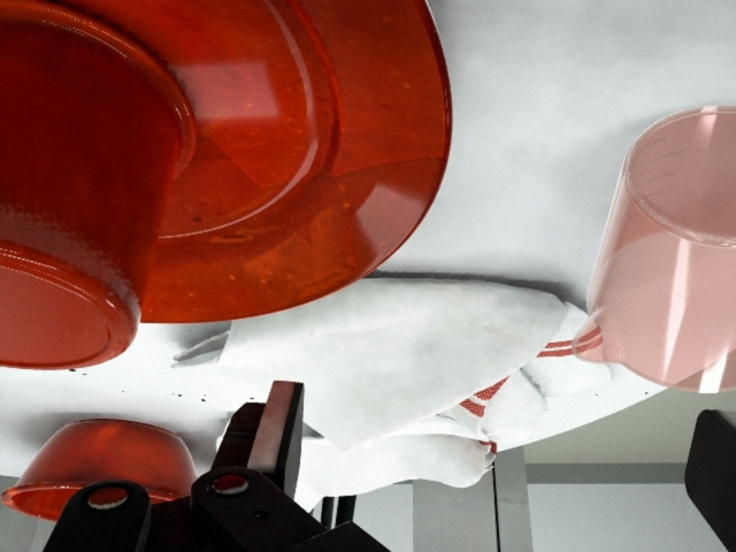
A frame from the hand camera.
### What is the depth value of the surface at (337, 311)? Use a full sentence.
The distance between the lens and the surface at (337, 311) is 353 mm.

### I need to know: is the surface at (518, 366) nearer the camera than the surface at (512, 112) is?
no

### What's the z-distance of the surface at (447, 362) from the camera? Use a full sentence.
The surface at (447, 362) lies at roughly 367 mm from the camera.

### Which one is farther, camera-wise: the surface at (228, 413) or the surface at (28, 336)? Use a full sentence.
Of the surface at (228, 413) and the surface at (28, 336), the one with the larger depth is the surface at (228, 413).

